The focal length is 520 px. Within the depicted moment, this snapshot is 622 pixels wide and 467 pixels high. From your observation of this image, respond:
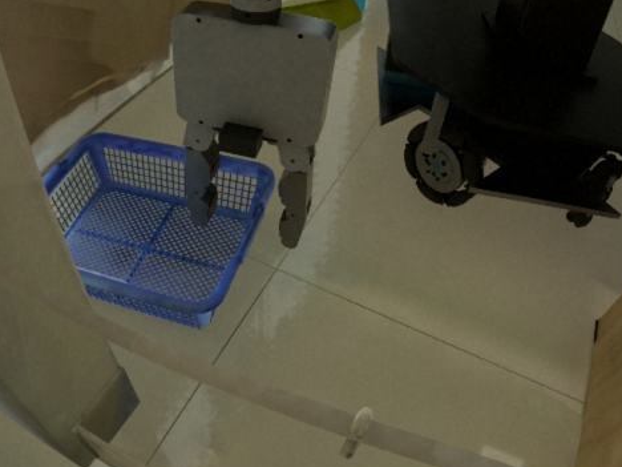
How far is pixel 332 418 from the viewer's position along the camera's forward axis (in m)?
0.180

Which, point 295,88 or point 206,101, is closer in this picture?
point 295,88

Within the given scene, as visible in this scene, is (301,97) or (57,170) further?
(57,170)

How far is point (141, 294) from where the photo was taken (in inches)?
23.19

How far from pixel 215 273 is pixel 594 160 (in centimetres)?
65.7

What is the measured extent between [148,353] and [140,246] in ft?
1.897

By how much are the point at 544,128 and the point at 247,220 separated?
1.502 ft

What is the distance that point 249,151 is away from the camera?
51.5 centimetres

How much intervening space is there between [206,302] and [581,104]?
23.57 inches

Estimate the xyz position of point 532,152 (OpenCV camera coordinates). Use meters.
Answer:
(0.360, -0.136, 0.789)

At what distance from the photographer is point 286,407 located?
186mm

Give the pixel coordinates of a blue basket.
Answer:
[254, 217]

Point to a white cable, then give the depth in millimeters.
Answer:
(165, 355), 210 millimeters

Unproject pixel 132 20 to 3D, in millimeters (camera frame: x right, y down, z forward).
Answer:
(-331, -405, 881)

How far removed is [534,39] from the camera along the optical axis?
0.717 meters

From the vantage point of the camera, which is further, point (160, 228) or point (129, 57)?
point (129, 57)

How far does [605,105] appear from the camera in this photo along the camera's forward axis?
697 millimetres

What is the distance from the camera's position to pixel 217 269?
0.743 meters

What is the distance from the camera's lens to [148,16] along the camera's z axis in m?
0.918
